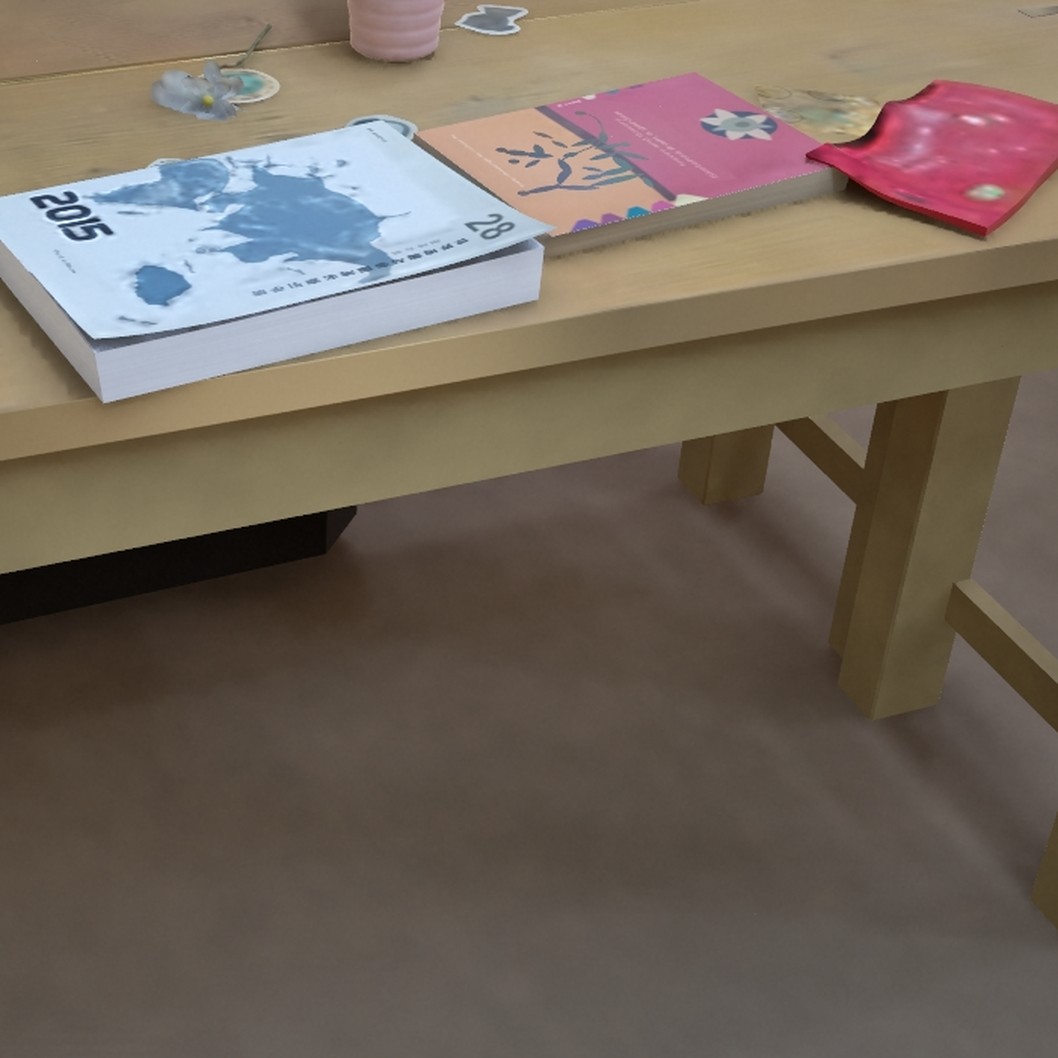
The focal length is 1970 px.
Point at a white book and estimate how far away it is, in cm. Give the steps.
Location: (293, 222)
Opposite edges: (22, 305), (511, 207)
Size in the image = √((511 − 22)² + (305 − 207)²) = 499 px
Actual size ≈ 28.8 cm
Depth = focal length × actual size / size in the image = 1970 × 28.8 / 499 = 113.7 cm
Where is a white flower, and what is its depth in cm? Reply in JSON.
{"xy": [199, 89], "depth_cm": 134.0}
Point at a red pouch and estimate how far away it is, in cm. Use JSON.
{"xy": [1022, 139], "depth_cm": 131.3}
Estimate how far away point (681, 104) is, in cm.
132.7
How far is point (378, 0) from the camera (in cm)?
139.4
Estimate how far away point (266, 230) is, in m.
1.14
